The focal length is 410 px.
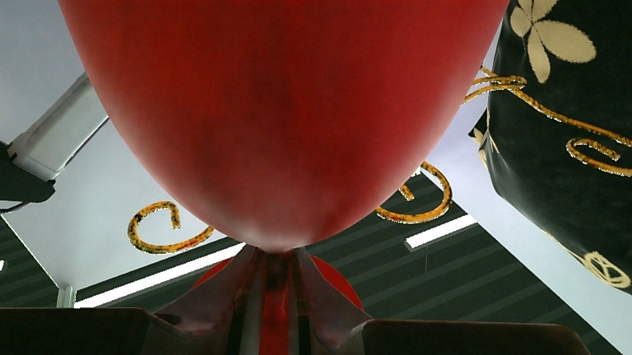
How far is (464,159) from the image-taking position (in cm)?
106.0

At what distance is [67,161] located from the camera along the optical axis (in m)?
0.582

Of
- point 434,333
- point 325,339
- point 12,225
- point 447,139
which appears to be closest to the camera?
point 434,333

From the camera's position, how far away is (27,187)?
527 mm

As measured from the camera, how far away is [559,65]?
353mm

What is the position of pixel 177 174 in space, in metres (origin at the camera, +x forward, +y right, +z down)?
(0.068, -0.023, 0.000)

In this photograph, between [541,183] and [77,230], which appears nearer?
[541,183]

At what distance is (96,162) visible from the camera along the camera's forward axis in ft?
3.023

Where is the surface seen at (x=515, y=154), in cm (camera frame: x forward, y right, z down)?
(46.7, 22.6, -2.6)

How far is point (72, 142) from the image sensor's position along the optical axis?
0.559 meters

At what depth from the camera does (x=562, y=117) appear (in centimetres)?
27.5

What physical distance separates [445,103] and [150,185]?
40.44 inches

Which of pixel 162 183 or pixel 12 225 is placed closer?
pixel 162 183

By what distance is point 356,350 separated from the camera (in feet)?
0.120

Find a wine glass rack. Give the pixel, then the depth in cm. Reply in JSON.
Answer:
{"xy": [500, 80], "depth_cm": 32.4}

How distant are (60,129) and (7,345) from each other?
23.92 inches

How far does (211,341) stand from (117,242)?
1114 millimetres

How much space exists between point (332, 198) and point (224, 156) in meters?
0.020
